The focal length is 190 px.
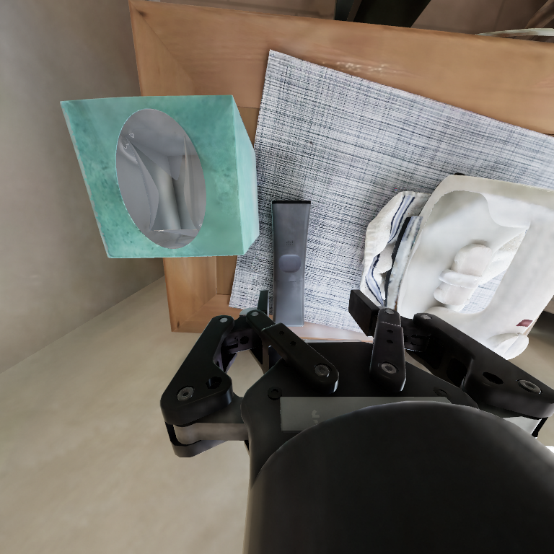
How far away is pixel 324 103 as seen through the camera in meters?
0.229

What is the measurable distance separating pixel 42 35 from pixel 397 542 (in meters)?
0.716

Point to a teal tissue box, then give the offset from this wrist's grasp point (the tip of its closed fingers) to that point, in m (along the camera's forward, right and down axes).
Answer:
(182, 146), offset (-0.033, -0.097, -0.112)

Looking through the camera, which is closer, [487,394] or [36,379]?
[487,394]

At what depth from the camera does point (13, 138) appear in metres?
0.316

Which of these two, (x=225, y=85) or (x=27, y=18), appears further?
(x=27, y=18)

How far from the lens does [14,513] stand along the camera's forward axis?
0.185 m

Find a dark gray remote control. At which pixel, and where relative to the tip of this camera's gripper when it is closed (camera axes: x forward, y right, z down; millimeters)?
(286, 242), offset (88, -15, -64)

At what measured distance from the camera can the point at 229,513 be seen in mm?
196

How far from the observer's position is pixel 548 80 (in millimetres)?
225

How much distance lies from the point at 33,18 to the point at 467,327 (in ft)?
2.655

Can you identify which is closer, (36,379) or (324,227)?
(324,227)

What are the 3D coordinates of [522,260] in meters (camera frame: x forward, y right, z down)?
(0.167, 0.214, -0.015)

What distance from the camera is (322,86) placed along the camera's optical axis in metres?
0.224

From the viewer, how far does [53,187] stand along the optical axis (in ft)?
1.241

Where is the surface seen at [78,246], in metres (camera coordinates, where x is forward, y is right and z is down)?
(0.434, -0.452, -0.070)

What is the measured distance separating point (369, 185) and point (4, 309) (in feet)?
2.015

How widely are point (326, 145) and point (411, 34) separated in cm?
13.5

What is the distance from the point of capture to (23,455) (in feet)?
0.740
